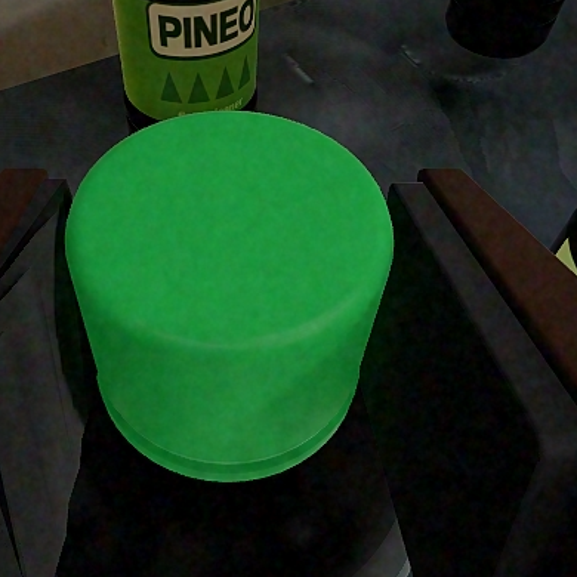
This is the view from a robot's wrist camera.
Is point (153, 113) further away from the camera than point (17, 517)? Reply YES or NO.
YES

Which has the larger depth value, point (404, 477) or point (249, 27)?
Point (249, 27)

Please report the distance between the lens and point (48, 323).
5.1 cm

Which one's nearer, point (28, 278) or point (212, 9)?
Point (28, 278)

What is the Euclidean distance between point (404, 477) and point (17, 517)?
3.2 cm

